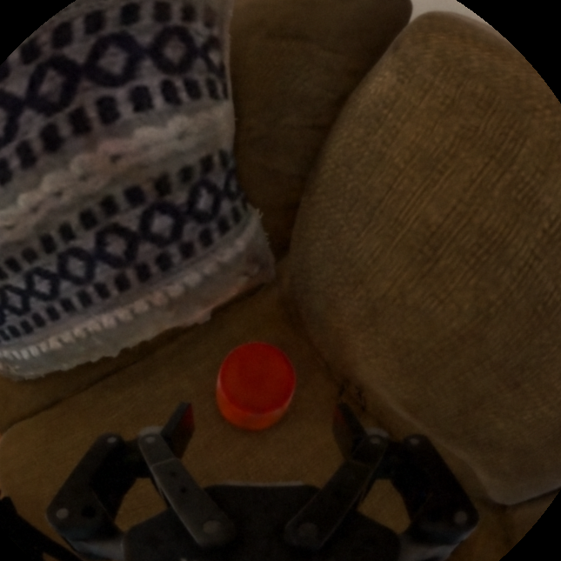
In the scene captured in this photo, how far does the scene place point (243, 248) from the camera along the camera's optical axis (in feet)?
0.811

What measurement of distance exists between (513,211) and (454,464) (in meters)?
0.311

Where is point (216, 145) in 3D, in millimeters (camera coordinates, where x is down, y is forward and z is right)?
(-118, 183, -54)

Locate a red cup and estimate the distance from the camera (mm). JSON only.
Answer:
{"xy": [264, 392], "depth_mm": 168}

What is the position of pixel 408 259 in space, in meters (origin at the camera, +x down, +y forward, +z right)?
(-0.015, 0.144, 0.084)

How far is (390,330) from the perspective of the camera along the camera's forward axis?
0.160 m

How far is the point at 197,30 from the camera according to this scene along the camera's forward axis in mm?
101

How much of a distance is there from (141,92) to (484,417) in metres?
0.319

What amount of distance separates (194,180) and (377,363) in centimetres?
21.5

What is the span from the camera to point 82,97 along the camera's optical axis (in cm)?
8.1

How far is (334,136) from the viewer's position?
20.8 cm

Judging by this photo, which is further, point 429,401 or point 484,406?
point 429,401

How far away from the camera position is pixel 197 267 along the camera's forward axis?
0.720ft

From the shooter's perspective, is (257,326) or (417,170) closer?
(417,170)

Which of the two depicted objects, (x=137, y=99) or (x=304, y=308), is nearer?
(x=137, y=99)

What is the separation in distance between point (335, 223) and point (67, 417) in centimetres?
40.0

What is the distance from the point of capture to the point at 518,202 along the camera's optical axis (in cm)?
8.3

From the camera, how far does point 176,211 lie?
0.612 feet
